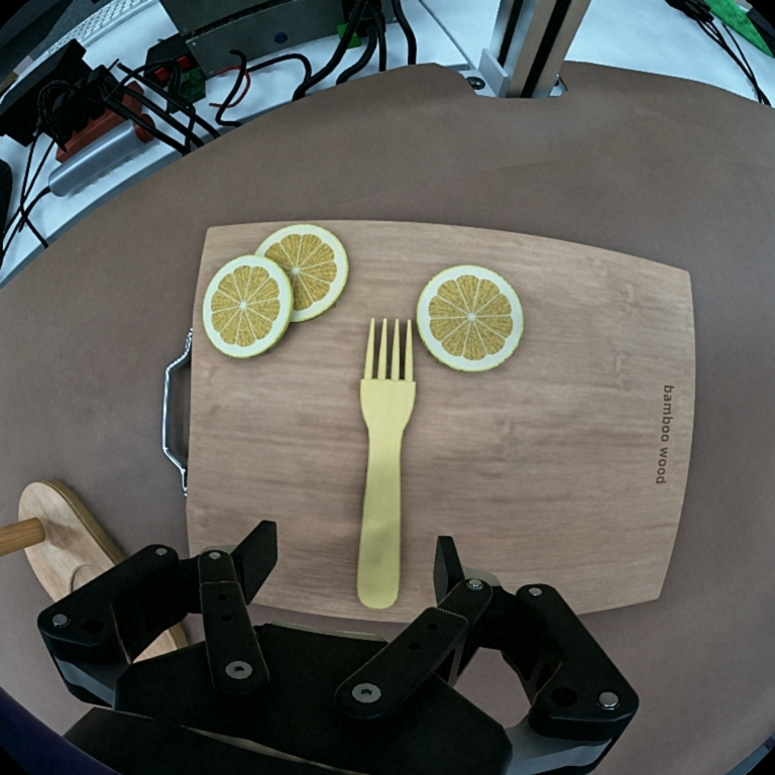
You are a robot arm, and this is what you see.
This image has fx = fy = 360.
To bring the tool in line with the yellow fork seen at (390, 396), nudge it right.
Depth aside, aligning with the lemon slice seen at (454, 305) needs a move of 5 cm right and 11 cm up.
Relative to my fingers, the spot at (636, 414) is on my right.
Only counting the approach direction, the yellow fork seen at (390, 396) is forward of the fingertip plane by 3 cm.
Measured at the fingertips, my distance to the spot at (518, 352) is 13 cm.
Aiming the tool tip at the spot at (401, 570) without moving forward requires 2 cm right and 3 cm down.
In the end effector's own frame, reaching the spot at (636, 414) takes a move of 16 cm right, 5 cm up and 4 cm forward.
